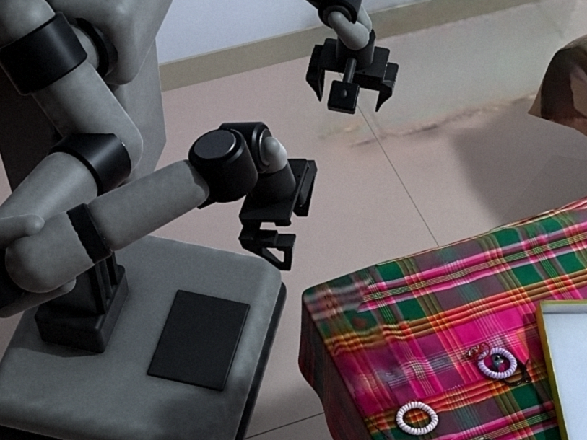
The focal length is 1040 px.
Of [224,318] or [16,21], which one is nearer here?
[16,21]

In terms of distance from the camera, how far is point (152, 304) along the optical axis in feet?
6.657

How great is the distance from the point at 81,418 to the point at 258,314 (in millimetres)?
395

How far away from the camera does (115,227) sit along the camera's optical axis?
108.6 centimetres

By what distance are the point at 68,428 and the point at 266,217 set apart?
835 mm

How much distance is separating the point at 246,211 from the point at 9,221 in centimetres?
29.4

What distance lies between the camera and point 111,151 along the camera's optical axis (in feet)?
4.147

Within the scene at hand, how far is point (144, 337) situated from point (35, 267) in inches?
36.64

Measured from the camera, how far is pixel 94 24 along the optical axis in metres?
1.266

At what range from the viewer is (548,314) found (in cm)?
164.5

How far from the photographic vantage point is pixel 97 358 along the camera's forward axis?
1.950 metres

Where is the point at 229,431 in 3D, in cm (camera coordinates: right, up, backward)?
(-11.6, -38.7, -188.0)

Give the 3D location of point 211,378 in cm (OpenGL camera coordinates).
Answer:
(-15.2, -29.5, -192.1)

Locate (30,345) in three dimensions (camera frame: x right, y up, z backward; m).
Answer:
(-0.500, -0.238, -1.965)

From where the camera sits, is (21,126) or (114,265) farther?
(114,265)

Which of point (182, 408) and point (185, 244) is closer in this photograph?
point (182, 408)

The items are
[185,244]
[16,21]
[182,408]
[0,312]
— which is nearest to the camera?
[0,312]

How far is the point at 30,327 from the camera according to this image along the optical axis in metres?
1.990

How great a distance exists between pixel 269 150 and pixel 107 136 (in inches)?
8.97

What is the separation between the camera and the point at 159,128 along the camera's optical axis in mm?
1601

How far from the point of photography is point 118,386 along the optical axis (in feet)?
6.276

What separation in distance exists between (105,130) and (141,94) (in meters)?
0.217

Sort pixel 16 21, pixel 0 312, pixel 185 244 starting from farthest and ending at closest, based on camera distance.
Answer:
pixel 185 244, pixel 16 21, pixel 0 312
